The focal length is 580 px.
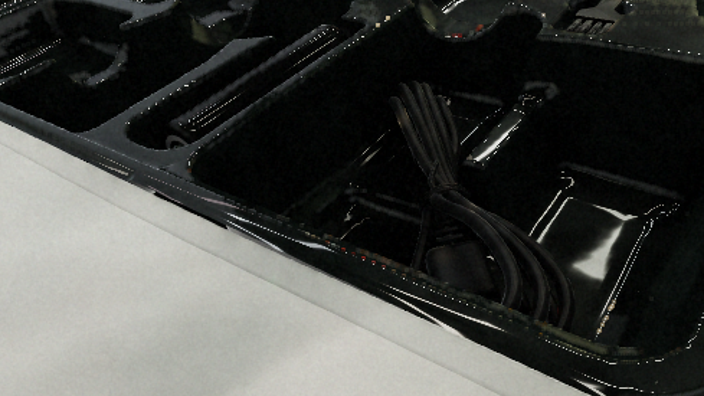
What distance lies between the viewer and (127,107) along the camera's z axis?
0.20m

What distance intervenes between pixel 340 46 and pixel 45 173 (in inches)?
3.48

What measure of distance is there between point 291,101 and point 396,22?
0.169 ft

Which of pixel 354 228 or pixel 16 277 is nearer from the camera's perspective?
pixel 16 277

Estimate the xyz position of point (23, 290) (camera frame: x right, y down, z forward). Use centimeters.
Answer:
(-4.8, 1.4, 8.4)

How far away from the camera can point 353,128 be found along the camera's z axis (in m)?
0.18

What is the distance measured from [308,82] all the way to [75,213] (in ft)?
0.25

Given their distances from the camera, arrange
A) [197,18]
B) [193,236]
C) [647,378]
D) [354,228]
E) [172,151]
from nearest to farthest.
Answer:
[647,378]
[193,236]
[172,151]
[354,228]
[197,18]

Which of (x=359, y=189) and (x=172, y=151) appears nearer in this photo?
(x=172, y=151)

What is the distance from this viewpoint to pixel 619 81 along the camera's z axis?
6.19 inches

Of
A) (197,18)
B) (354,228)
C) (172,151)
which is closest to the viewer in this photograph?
(172,151)

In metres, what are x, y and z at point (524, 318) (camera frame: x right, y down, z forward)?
(0.026, 0.018, 0.087)

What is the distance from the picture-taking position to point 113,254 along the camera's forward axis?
92mm

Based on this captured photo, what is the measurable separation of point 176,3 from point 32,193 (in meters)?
0.12

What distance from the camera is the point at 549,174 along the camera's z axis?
17.2cm

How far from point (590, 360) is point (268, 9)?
0.665 feet

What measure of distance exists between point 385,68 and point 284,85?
4.3cm

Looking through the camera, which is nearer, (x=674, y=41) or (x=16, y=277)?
(x=16, y=277)

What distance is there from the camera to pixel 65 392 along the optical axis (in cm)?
6.8

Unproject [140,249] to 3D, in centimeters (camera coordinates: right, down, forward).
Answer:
(-3.4, 0.8, 9.3)

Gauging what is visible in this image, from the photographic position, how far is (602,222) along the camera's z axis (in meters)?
0.16

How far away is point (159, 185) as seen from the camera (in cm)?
11.8

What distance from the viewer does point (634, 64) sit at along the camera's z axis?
15.4 centimetres
